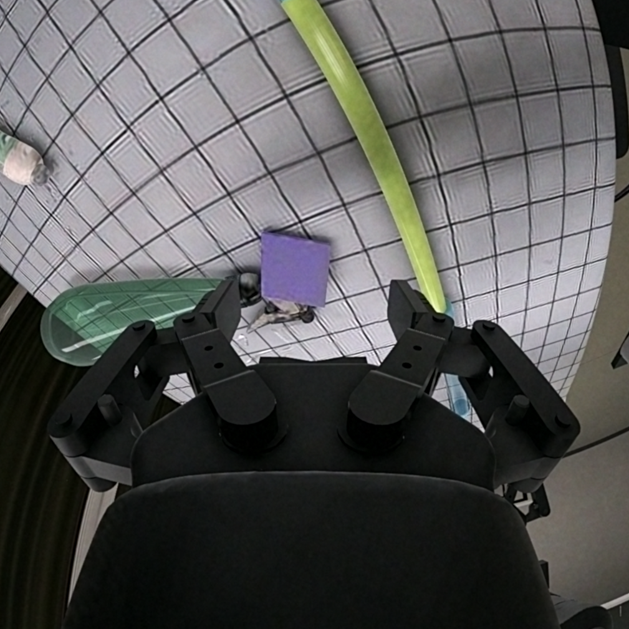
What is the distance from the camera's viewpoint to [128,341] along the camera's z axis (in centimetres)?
9.0

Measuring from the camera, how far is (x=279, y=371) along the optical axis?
8.1 cm

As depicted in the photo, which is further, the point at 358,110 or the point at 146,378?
the point at 358,110

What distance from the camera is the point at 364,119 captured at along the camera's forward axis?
0.159m

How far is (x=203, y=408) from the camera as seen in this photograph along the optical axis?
0.068 meters

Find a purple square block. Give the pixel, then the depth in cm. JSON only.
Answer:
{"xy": [303, 258], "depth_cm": 25.1}

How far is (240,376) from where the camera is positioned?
6.6 cm

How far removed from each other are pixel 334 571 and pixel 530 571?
23 millimetres

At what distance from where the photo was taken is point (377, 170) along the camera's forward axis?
0.612 ft

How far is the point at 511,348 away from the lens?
86mm

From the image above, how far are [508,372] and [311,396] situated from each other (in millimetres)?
57

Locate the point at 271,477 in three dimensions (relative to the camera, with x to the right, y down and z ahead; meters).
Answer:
(-0.004, 0.015, 0.026)

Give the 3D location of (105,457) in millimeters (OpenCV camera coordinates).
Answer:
(-51, 35, 58)

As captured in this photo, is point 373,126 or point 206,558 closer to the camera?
point 206,558

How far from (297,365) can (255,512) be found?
0.061 metres

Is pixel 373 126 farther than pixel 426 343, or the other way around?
pixel 373 126

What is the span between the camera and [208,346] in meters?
0.081

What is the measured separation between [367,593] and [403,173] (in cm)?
21.6
